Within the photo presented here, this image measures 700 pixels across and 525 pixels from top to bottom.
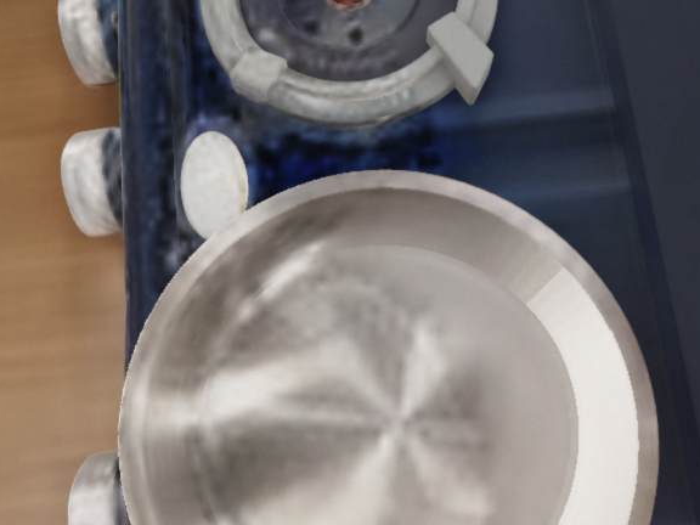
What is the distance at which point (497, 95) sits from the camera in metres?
0.193

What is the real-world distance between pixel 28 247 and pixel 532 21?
6.27 inches

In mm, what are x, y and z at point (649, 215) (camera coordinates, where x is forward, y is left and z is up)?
(180, -70, 11)

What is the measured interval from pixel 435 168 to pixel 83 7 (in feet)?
0.348

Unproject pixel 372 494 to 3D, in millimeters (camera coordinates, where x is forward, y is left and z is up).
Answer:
(160, -5, -48)

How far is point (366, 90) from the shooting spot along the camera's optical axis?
18.6cm

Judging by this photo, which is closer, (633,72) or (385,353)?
(385,353)

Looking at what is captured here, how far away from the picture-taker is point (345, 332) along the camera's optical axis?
0.551 ft

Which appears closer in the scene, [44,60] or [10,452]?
[10,452]

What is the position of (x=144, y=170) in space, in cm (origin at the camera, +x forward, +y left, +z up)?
(18.8, 5.1, 2.3)

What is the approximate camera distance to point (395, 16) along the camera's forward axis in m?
0.193

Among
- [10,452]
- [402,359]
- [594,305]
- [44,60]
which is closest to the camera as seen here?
[594,305]

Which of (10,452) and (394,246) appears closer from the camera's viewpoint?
(394,246)

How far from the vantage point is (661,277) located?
17.7 centimetres

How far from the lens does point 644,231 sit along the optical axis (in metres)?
0.181

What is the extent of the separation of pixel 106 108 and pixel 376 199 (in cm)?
12.6

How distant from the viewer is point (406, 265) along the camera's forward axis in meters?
0.171

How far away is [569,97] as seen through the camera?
192mm

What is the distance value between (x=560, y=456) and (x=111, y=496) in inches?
4.01

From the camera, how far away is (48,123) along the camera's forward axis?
0.242 meters

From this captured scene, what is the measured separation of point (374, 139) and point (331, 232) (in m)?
0.039

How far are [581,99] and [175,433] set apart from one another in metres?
0.125

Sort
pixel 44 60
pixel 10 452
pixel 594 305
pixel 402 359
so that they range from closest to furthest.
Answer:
1. pixel 594 305
2. pixel 402 359
3. pixel 10 452
4. pixel 44 60
